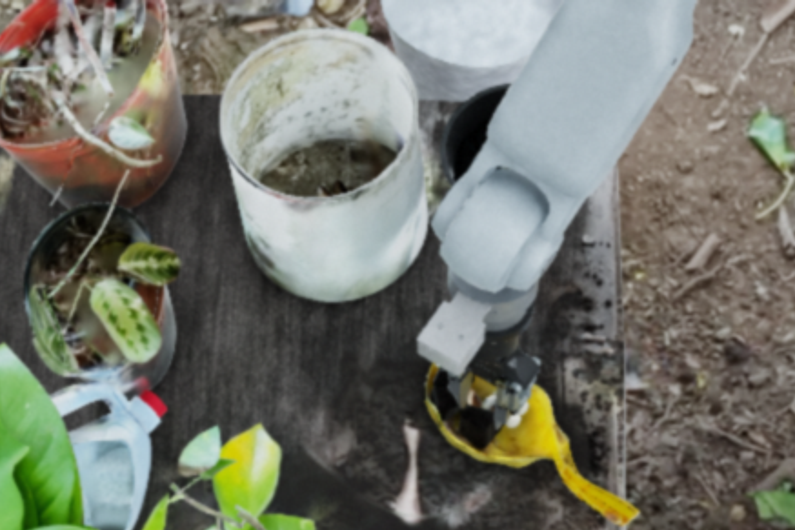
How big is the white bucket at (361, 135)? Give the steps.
Physical size: about 26.5 cm
Edges: (310, 27), (335, 302)
Size in the image = sqrt((335 - 310)^2 + (302 - 27)^2) = 276 px
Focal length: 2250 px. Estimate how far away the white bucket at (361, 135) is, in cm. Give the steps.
Distance from the camera = focal length * physical size / size in the image = 2250 * 26.5 / 276 = 216.0 cm
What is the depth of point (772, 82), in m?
3.022
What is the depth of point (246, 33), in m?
3.123
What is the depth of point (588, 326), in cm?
212.3
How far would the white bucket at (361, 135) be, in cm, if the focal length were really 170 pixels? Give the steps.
Distance from the camera = focal length * physical size / size in the image = 170 * 26.5 / 276 = 16.3 cm
